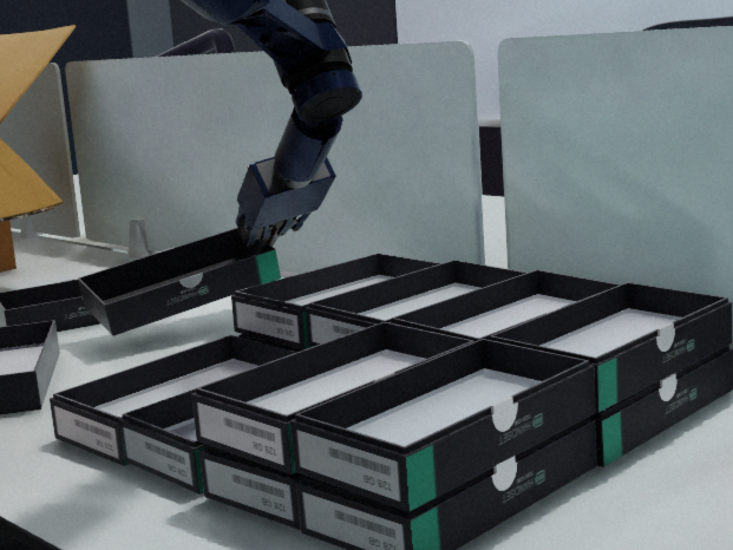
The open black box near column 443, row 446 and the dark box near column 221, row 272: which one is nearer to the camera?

open black box

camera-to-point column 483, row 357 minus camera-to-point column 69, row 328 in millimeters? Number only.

-495

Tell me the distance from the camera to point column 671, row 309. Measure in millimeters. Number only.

1014

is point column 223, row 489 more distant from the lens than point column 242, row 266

No

